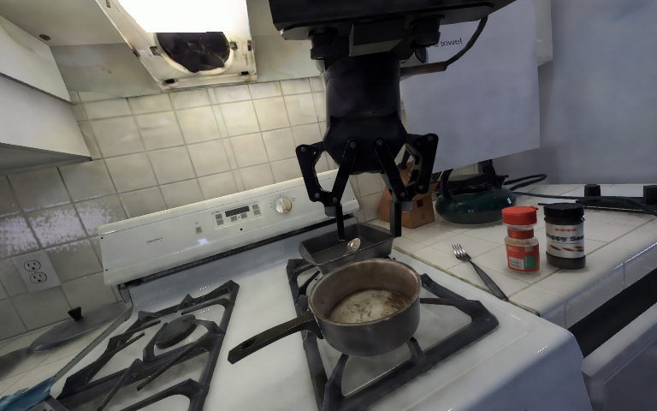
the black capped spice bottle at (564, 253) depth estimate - 33.7 centimeters
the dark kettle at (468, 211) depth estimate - 57.5 centimeters
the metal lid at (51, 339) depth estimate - 48.1 centimeters
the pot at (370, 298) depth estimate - 34.6 centimeters
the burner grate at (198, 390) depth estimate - 27.6 centimeters
